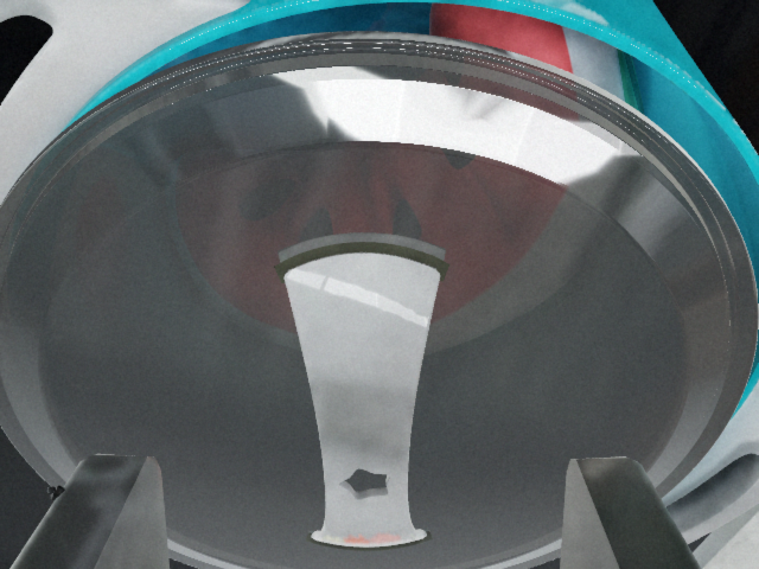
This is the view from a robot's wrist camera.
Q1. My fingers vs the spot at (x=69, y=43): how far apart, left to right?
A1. 3.3 centimetres left.

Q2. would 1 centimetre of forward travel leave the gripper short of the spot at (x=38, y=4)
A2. Yes.

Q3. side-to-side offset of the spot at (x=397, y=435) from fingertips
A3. 0.4 centimetres right.

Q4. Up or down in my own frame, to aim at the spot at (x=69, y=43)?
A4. Up.

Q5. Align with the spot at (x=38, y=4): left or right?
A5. Left.

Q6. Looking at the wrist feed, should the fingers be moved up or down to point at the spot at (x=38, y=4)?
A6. Up.

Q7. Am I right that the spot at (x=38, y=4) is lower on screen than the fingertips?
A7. No.

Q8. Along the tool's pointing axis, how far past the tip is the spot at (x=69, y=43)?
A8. Roughly 2.4 centimetres.

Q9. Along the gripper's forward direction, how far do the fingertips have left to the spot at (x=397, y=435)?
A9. Roughly 2.3 centimetres.

